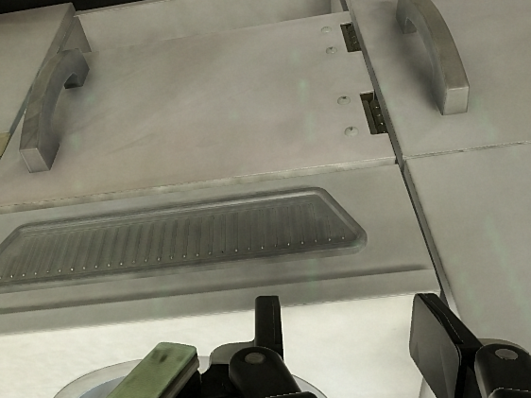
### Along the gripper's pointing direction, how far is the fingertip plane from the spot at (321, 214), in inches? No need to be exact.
4

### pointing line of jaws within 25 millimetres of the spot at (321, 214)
Yes.

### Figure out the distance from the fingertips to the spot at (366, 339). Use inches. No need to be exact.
3

